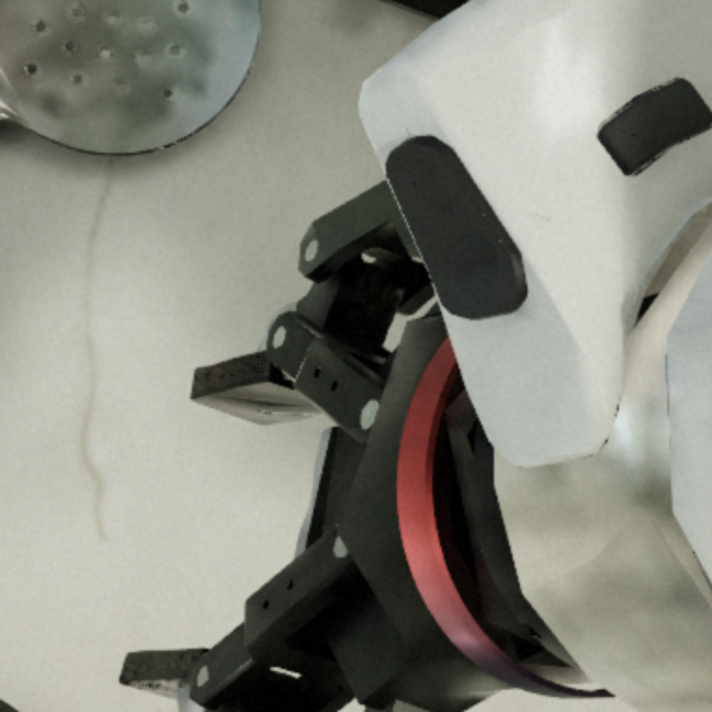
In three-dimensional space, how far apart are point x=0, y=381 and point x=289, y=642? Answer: About 26.6 cm, straight-line.
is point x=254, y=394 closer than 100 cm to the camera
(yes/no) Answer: yes
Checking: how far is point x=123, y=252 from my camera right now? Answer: The camera is 82.5 cm from point x=123, y=252.
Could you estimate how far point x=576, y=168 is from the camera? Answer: The depth is 44.7 cm.
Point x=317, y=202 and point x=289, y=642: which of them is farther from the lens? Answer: Point x=317, y=202, it's more distant.
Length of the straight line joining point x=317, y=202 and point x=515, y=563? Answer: Somewhere around 37.5 cm.
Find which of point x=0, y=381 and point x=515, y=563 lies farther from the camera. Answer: Point x=0, y=381 is the more distant one.
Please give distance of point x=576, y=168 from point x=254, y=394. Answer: They're about 19.1 cm apart.
